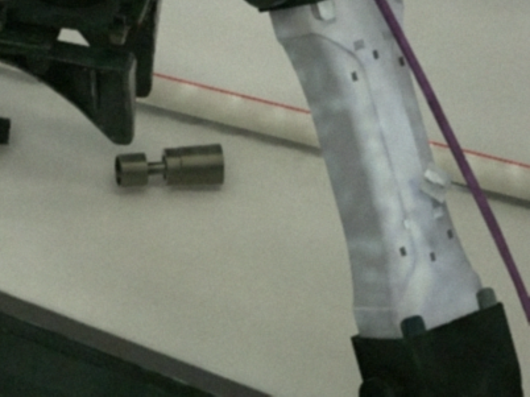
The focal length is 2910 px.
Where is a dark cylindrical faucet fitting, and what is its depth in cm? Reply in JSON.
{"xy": [190, 169], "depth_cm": 198.9}
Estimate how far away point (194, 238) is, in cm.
195.8
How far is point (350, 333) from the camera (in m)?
1.878
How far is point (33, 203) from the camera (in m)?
1.985
